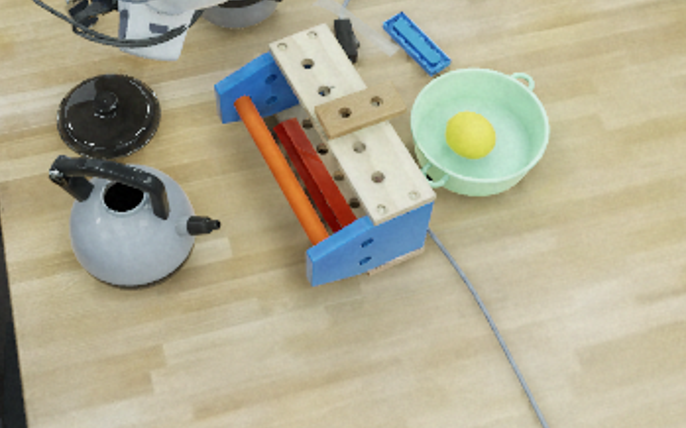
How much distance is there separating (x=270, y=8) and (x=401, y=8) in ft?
0.55

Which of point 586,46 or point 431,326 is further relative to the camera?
point 586,46

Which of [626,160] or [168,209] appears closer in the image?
[168,209]

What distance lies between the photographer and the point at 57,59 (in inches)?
48.56

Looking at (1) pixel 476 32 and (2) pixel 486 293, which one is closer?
(2) pixel 486 293

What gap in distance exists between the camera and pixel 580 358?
1067 millimetres

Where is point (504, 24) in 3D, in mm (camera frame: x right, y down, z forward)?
(203, -239, 1291)

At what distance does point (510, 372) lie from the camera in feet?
3.46

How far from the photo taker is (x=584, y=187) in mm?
1174

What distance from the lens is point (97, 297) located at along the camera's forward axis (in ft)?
3.53

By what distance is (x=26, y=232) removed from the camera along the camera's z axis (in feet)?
3.65

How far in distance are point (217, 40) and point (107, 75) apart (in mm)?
146

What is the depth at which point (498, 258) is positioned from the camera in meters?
1.12

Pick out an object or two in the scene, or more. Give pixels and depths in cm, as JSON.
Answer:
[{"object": "wooden plank", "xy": [388, 101], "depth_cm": 106.1}, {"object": "blue elongated block", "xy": [407, 36], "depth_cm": 125.7}, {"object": "black pot lid", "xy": [111, 122], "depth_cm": 116.9}, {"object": "toy lemon", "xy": [476, 142], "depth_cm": 114.2}, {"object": "grey kettle", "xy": [116, 242], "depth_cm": 102.8}]

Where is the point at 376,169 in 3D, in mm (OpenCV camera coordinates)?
(34, -45, 1030)

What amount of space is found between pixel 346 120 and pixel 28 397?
43.6cm

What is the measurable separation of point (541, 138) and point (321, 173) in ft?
0.83

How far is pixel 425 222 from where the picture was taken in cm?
106.1
